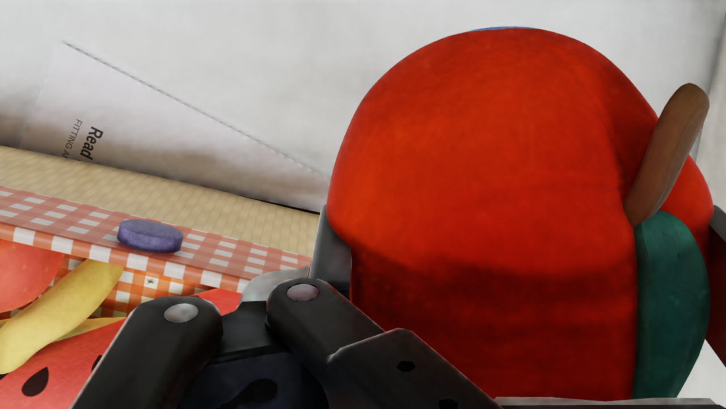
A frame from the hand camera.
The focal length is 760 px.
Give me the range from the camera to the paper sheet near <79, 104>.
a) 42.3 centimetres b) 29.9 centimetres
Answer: b)
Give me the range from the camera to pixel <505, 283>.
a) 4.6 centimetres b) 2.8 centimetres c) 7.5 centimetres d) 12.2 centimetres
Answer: d)
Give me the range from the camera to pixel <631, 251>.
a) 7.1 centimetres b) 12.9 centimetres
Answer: b)
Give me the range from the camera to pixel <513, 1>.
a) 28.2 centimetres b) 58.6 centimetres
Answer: a)
